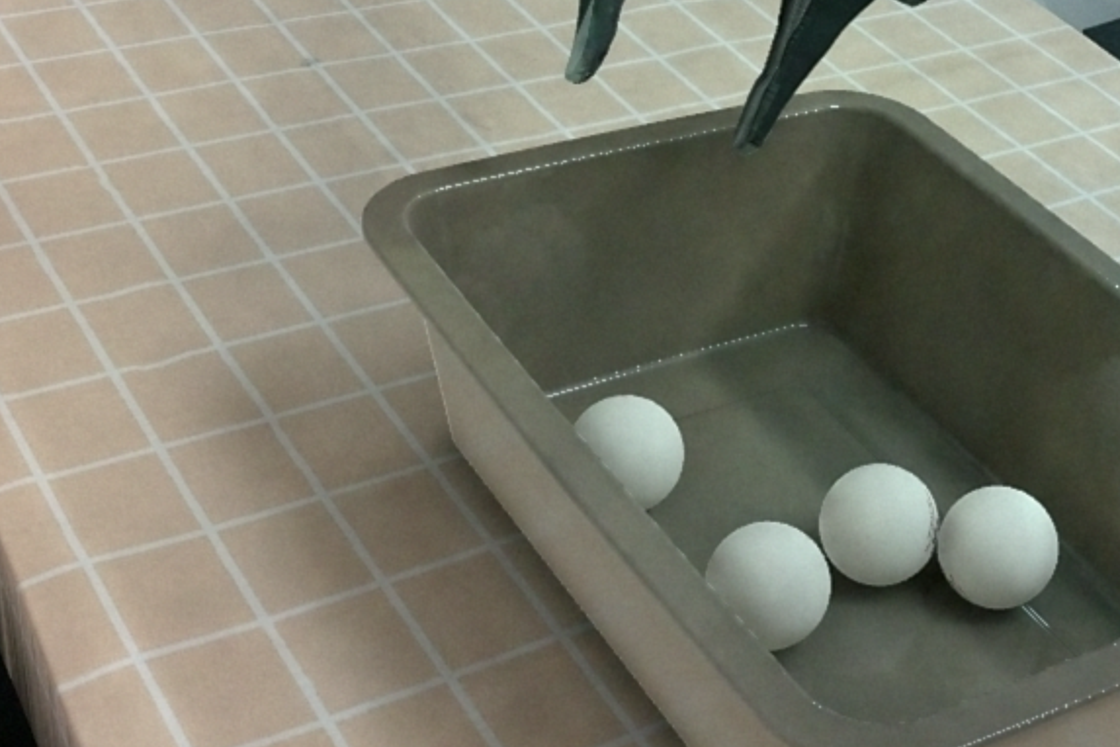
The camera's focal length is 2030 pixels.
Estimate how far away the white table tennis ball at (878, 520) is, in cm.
65.4
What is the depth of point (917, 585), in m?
0.688
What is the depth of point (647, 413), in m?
0.687
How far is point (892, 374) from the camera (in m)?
0.789
